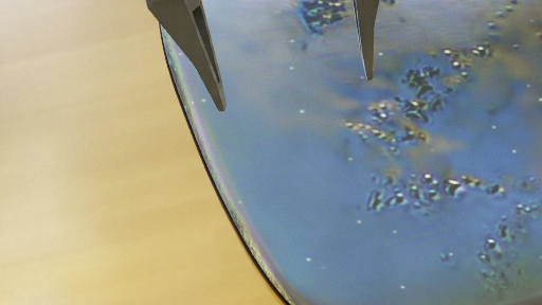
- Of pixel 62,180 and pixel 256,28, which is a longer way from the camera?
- pixel 62,180
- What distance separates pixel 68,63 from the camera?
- 1.130m
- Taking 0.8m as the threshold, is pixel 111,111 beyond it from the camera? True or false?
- true
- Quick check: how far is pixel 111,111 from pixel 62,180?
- 0.108m
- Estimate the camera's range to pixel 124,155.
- 1.064m
